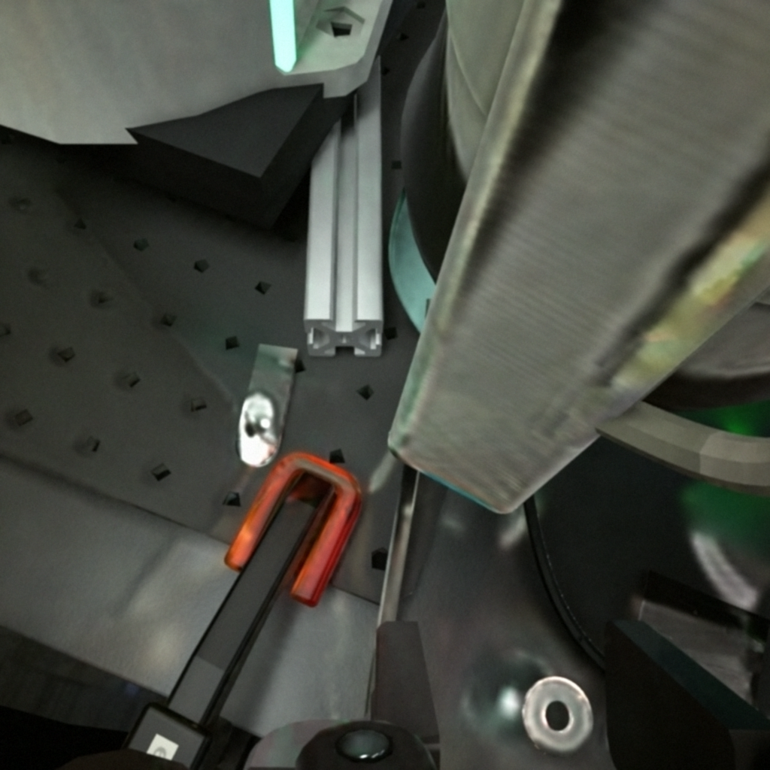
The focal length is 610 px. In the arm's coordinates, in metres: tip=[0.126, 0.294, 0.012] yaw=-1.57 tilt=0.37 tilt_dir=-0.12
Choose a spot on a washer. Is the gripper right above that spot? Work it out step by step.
Washer: at (554, 689)
Spot straight below the gripper: (435, 676)
Gap right in the picture ~ 0.036 m
Gap up in the picture ~ -0.003 m
Picture right, in the arm's axes = (cos(yaw), sin(yaw)) = (cos(-1.57), sin(-1.57)) = (0.001, -1.000)
Picture up, in the arm's axes = (-sin(yaw), cos(yaw)) = (1.000, 0.001)
Move = gap right * picture right + gap up * picture up = 0.036 * (0.001, -1.000) + (-0.003) * (1.000, 0.001) = (-0.003, -0.036) m
Goal = tip + move = (0.126, 0.294) + (-0.003, -0.036) = (0.123, 0.258) m
Length of the move = sqrt((-0.003)**2 + (-0.036)**2) = 0.036 m
Lined up (within 0.02 m)? 0.036 >= 0.02, so no
